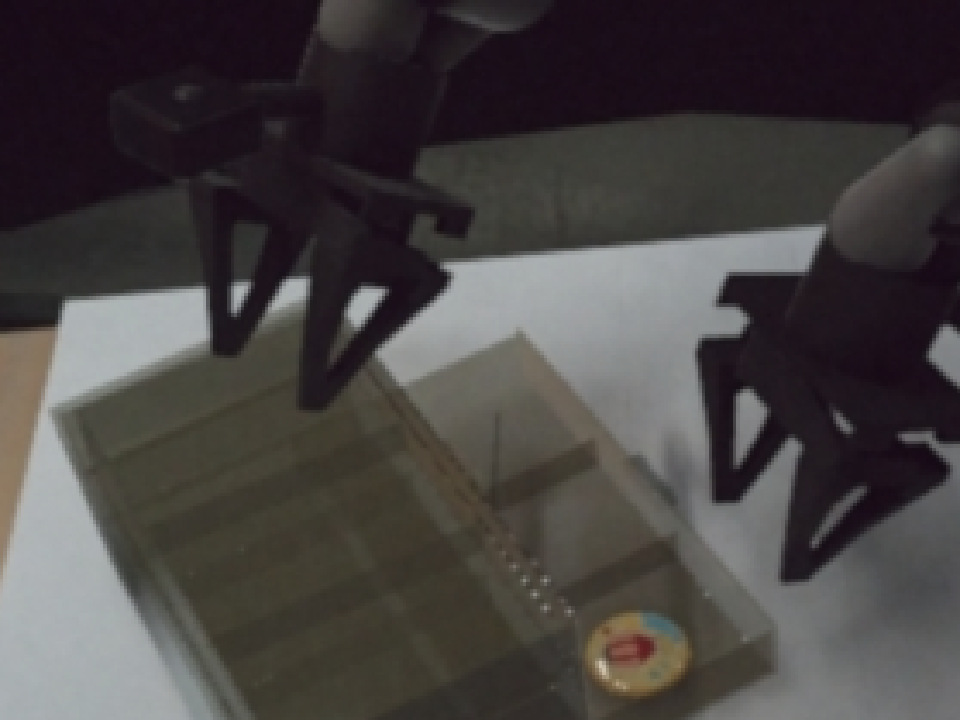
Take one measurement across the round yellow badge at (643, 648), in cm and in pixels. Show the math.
Physical size ≈ 4.3 cm
Edges: (592, 674), (680, 630)
Size in the image = √((680 − 592)² + (674 − 630)²) = 98 px
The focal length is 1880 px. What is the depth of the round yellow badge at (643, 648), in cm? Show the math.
Depth = focal length × physical size / size in the image = 1880 × 4.3 / 98 = 82.5 cm
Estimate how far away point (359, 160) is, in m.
0.740
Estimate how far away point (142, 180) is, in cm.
205.4
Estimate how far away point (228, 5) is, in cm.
191.3
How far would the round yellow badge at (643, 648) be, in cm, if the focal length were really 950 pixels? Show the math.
Depth = focal length × physical size / size in the image = 950 × 4.3 / 98 = 41.7 cm
